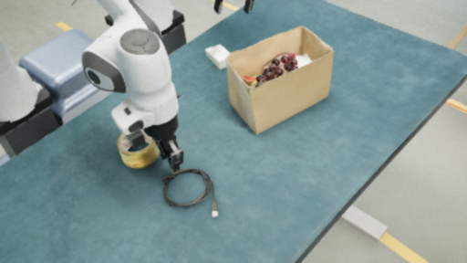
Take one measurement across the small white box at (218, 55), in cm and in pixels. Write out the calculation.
True size: about 5.3 cm
Edge pixels: (212, 61), (225, 49)
Apparent size = sqrt((225 - 212)^2 + (61 - 49)^2) = 18 px
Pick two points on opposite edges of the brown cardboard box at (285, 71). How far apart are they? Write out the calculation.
True size: about 28.3 cm
Edge pixels: (230, 100), (331, 49)
Apparent size = sqrt((331 - 230)^2 + (100 - 49)^2) = 113 px
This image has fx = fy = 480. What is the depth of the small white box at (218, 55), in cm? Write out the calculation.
Depth = focal length * true size / apparent size = 480 * 5.3 / 18 = 141.3 cm
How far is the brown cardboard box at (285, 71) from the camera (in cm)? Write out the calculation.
Depth = focal length * true size / apparent size = 480 * 28.3 / 113 = 120.2 cm
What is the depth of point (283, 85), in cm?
114.0
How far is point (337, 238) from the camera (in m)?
1.831
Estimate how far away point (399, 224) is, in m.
1.852
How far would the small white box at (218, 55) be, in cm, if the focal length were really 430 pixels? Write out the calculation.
Depth = focal length * true size / apparent size = 430 * 5.3 / 18 = 126.6 cm
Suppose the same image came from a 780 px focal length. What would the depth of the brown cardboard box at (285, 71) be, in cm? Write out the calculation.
Depth = focal length * true size / apparent size = 780 * 28.3 / 113 = 195.3 cm
